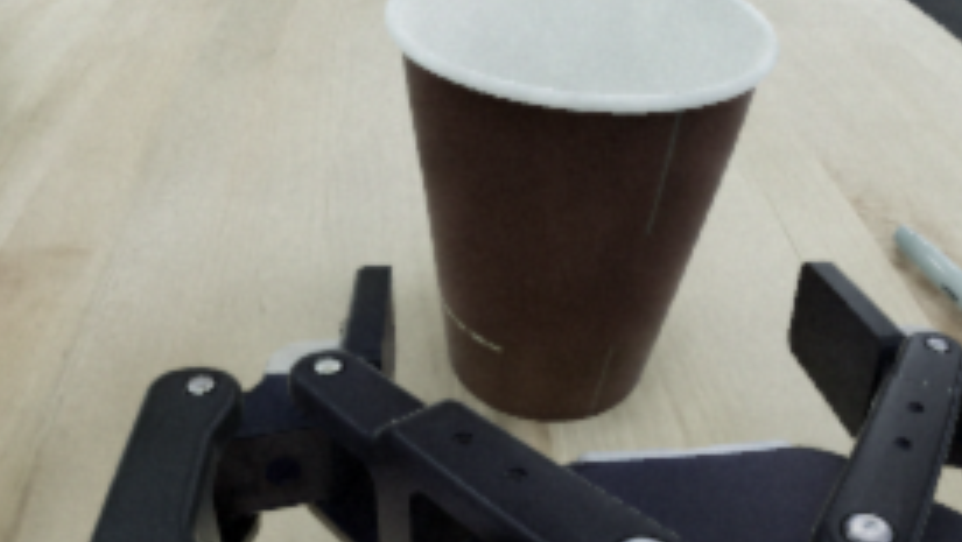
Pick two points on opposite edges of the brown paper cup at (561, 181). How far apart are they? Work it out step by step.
Actual size ≈ 7.1 cm
Edges: (427, 207), (734, 149)
Size in the image = √((734 - 427)² + (207 - 149)²) = 312 px
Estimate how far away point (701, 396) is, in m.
0.22
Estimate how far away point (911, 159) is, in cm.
33.5
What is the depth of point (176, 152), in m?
0.32
